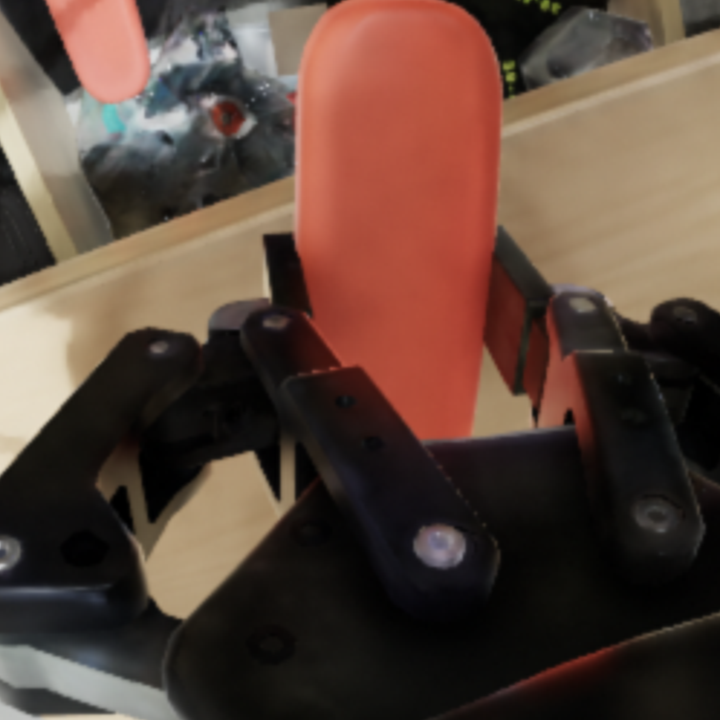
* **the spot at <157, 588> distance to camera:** 11.7 in
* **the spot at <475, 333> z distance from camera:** 6.4 in
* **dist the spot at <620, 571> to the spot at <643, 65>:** 7.5 in
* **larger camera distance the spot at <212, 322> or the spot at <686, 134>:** the spot at <686, 134>
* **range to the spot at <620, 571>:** 3.1 in
